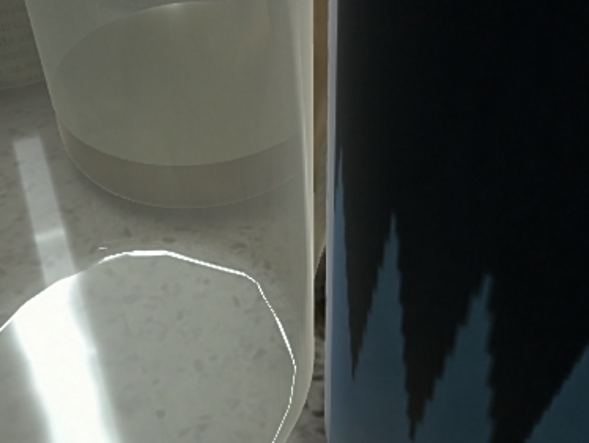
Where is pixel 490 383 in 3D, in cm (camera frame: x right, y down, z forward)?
(2.7, 2.2, 11.0)

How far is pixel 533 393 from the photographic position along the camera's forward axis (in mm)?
108

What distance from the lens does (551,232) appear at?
0.09 meters

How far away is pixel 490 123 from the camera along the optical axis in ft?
0.27

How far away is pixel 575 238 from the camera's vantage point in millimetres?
87

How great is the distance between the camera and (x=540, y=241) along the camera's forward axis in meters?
0.09

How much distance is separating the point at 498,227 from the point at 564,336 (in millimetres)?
18

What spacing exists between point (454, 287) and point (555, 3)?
43 millimetres

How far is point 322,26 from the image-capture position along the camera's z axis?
150 mm

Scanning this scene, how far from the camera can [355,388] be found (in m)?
0.14

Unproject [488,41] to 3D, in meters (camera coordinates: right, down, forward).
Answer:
(0.019, -0.017, 0.077)

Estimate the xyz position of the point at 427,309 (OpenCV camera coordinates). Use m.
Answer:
(0.018, 0.012, 0.109)

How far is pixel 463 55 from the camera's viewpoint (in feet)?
0.26

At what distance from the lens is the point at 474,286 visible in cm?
10.0
